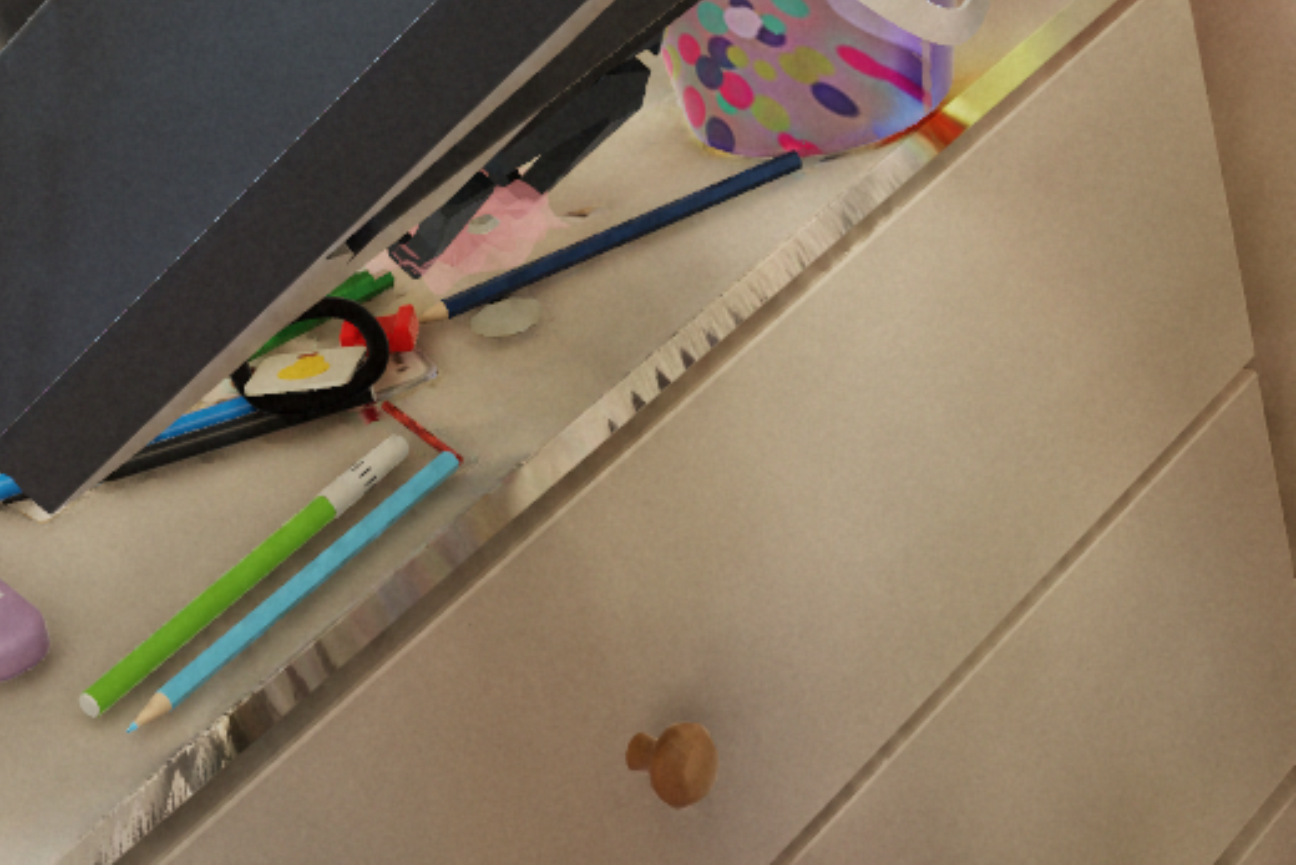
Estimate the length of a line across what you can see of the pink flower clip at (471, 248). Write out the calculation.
True span ≈ 5.3 cm
Edges: (423, 280), (548, 199)
Span in the image = √((548 − 423)² + (280 − 199)²) = 149 px
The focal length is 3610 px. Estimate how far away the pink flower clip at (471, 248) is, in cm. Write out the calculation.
Distance from the camera = focal length × true span ÷ span in the image = 3610 × 5.3 ÷ 149 = 128.4 cm
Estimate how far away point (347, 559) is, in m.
1.17
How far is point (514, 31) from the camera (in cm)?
77.6
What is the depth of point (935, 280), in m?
1.37
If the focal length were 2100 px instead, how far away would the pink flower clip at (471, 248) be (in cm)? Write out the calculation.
Distance from the camera = focal length × true span ÷ span in the image = 2100 × 5.3 ÷ 149 = 74.7 cm
